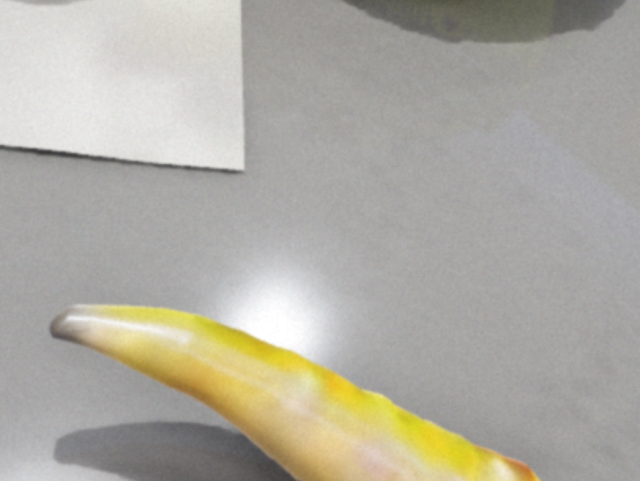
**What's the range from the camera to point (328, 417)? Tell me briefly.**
Seen from the camera, point (328, 417) lies at a depth of 25.9 cm.

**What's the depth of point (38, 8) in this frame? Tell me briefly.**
From where the picture was taken, point (38, 8) is about 37.7 cm away.

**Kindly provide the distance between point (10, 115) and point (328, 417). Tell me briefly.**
From point (10, 115) to point (328, 417) it is 16.4 cm.

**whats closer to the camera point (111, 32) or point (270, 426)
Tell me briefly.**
Between point (111, 32) and point (270, 426), the one that comes first in depth is point (270, 426).

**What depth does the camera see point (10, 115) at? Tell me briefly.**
Relative to the camera, point (10, 115) sits at a depth of 34.6 cm.

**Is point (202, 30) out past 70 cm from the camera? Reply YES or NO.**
NO.

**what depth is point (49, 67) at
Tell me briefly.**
The range from the camera to point (49, 67) is 36.2 cm.

